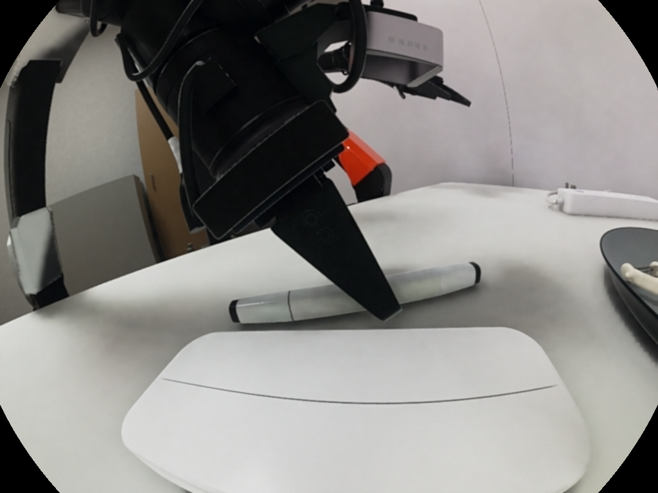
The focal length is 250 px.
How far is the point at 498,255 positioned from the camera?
0.570 ft

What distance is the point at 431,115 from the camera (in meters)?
0.604

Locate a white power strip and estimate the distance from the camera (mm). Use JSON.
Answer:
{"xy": [606, 199], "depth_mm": 198}

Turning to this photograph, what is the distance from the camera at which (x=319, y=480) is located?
0.031m

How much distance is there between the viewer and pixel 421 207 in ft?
1.220

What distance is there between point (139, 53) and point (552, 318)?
0.811 feet

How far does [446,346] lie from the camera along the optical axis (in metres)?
0.061

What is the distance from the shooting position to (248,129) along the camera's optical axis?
8.2 centimetres

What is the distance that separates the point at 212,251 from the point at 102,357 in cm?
20.1

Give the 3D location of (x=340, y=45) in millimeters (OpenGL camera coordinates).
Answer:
(46, 775, -752)

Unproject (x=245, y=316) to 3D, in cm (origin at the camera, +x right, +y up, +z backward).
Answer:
(-4.7, -3.9, -13.2)

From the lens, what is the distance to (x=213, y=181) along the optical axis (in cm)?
38.1

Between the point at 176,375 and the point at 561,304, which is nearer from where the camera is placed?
the point at 176,375

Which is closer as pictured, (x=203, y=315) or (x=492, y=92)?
(x=203, y=315)

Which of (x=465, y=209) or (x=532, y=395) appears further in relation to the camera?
(x=465, y=209)

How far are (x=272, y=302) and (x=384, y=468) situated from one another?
10.7cm

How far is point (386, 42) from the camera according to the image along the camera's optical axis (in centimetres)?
8.0

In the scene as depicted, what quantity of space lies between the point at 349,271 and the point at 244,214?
0.048m
